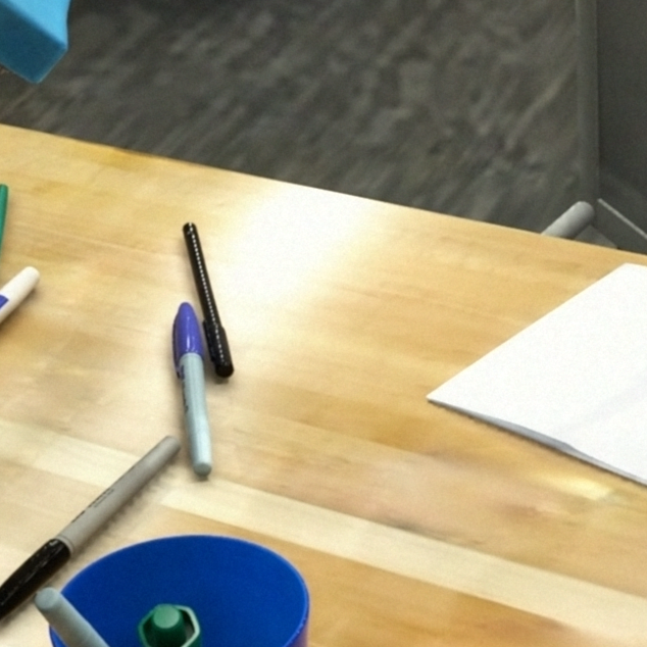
Of the pair the marker seen at (72, 535) and the spot at pixel (72, 621), the one farther out is the marker seen at (72, 535).
The white paper seen at (639, 366) sits 0.978m from the camera.
The spot at pixel (388, 461) appears at a camera distance of 0.931m.
A string stretched from the marker seen at (72, 535) to the spot at pixel (72, 621) would measure 0.235m.
